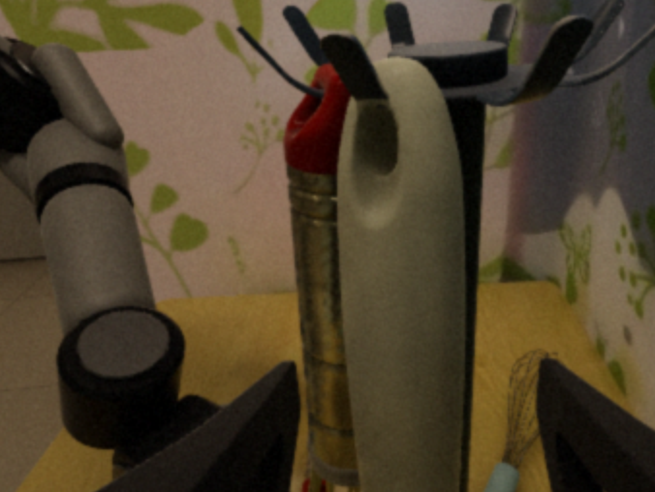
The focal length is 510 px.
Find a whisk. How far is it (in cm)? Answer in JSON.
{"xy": [413, 243], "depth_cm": 9.1}
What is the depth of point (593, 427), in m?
0.079
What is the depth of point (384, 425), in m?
0.102
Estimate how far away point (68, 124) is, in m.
0.415
